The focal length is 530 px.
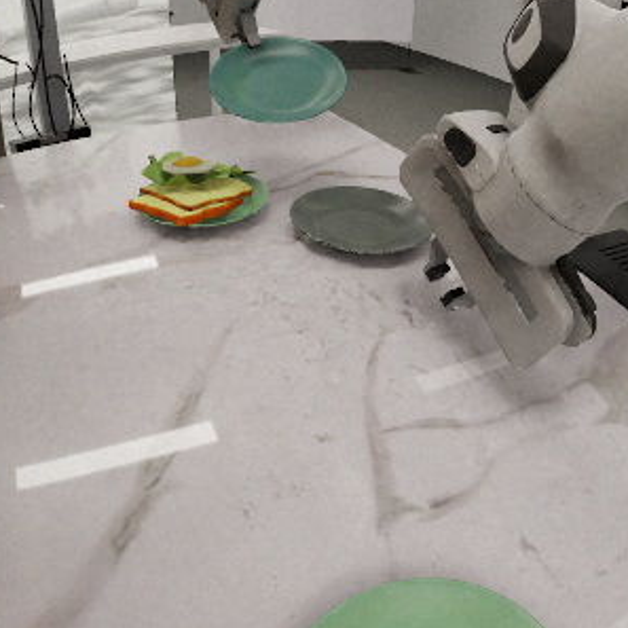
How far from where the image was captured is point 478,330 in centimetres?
51.5

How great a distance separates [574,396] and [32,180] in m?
0.837

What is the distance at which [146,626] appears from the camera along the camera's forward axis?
263 millimetres

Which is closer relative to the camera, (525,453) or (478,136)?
(478,136)

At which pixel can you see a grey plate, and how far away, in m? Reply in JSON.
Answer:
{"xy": [364, 208], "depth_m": 0.702}

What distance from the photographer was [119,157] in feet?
2.787

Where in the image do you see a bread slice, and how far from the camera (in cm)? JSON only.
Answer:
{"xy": [212, 193], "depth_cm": 65.4}

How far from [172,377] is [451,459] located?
0.788 ft

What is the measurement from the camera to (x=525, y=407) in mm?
435

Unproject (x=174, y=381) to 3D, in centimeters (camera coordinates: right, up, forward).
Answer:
(-11.8, -5.7, 43.1)

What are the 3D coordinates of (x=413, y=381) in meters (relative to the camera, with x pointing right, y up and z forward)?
(0.087, -0.058, 0.451)

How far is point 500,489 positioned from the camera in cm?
36.5

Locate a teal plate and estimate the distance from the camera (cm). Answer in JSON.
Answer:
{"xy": [288, 79], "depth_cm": 65.5}

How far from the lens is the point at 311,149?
2.949 feet

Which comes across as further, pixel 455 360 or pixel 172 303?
pixel 172 303

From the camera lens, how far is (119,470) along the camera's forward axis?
35.4cm

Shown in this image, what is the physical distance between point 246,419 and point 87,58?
6.496 feet

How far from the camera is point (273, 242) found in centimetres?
62.6

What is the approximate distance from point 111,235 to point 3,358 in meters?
0.240

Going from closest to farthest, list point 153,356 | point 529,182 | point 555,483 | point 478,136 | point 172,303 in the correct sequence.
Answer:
point 529,182 → point 478,136 → point 555,483 → point 153,356 → point 172,303
